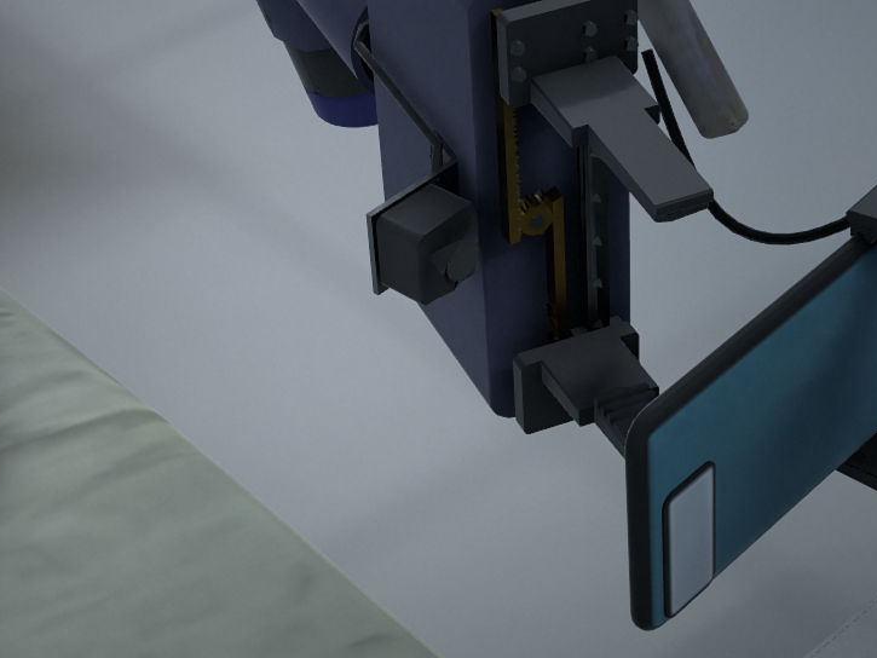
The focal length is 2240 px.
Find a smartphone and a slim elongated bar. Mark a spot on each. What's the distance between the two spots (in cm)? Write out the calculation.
Smartphone: pixel (762, 414), depth: about 54.4 cm
Slim elongated bar: pixel (669, 38), depth: about 78.1 cm
Difference in the image plane: about 12.5 cm
Depth difference = 78.1 - 54.4 = 23.7 cm
Distance = sqrt(difference in the image plane^2 + depth difference^2) = sqrt(12.5^2 + 23.7^2) = 26.8 cm
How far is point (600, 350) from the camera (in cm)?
65.0
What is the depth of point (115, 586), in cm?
109.5
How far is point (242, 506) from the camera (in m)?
1.133
